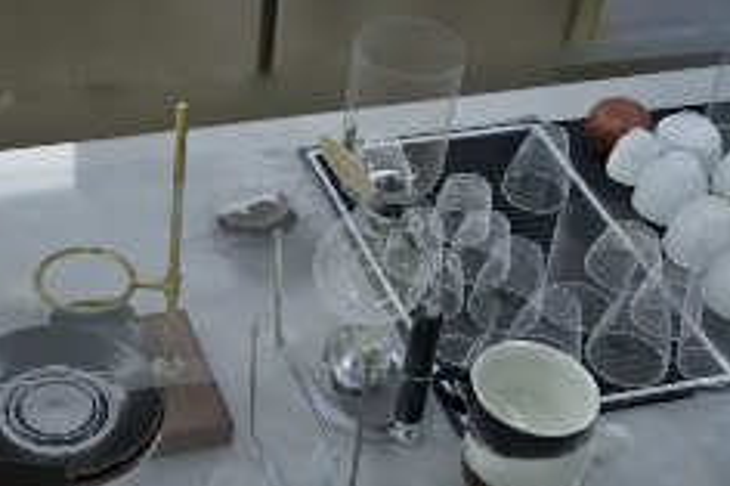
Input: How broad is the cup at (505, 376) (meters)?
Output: ~0.11 m
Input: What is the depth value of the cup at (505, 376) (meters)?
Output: ~1.20 m
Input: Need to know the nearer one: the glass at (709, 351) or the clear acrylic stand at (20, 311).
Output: The clear acrylic stand
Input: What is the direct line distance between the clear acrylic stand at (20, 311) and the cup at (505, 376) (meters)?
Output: ~0.44 m
